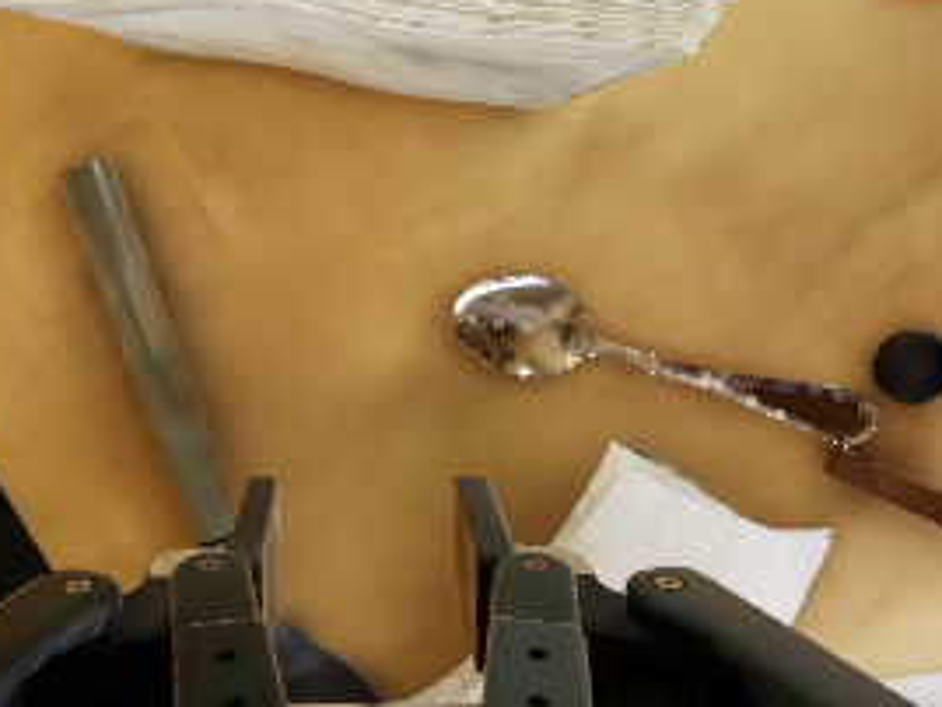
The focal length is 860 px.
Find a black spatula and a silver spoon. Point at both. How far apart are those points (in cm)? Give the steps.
Black spatula: at (159, 348), depth ≈ 33.8 cm
Silver spoon: at (562, 330), depth ≈ 36.0 cm
Gap in the image plane ≈ 16.3 cm
Depth gap = 36.0 − 33.8 = 2.2 cm
Straight-line distance = √(gap in the image plane² + depth gap²) = √(16.3² + 2.2²) = 16.4 cm
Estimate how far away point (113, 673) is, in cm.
12.2
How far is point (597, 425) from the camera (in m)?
0.369
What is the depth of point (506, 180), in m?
0.353
